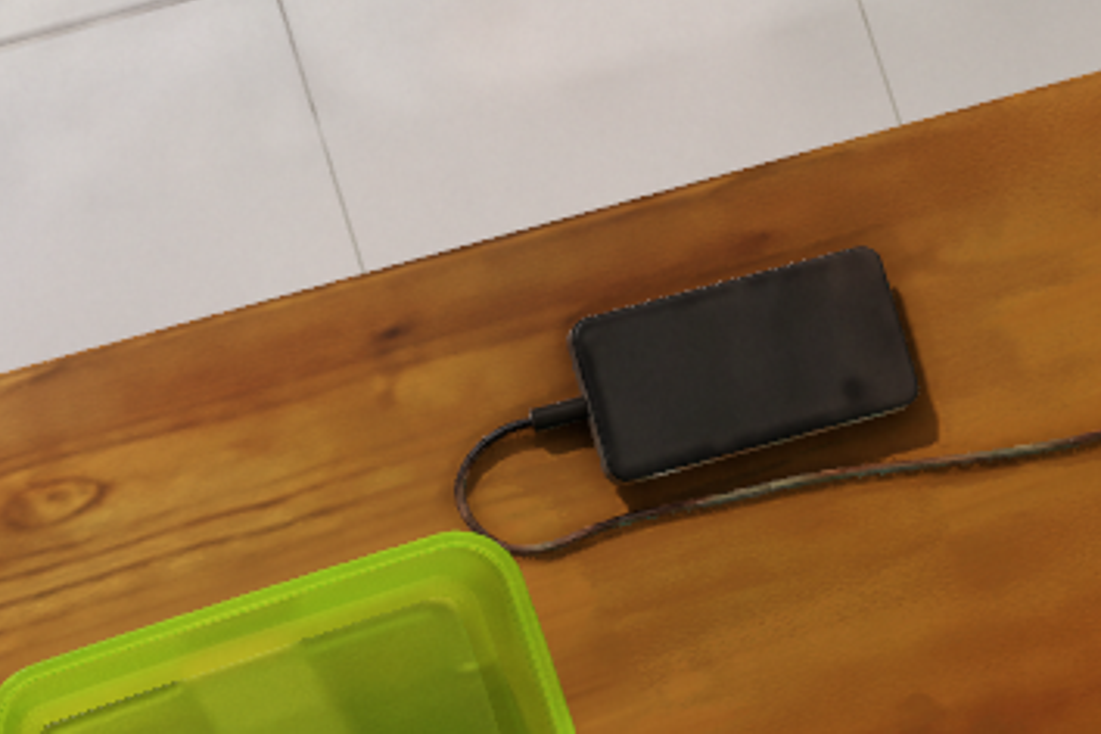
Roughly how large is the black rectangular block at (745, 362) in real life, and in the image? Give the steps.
Physical size ≈ 17.6 cm
Edge pixels: (532, 421), (898, 321)
Size in the image = √((898 - 532)² + (421 - 321)²) = 379 px
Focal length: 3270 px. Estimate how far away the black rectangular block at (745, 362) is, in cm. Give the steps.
Distance = focal length × physical size / size in the image = 3270 × 17.6 / 379 = 151.9 cm
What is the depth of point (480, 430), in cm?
149.9
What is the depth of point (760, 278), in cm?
151.2
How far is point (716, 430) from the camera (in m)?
1.495
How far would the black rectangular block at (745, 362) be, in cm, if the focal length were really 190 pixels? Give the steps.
Distance = focal length × physical size / size in the image = 190 × 17.6 / 379 = 8.8 cm
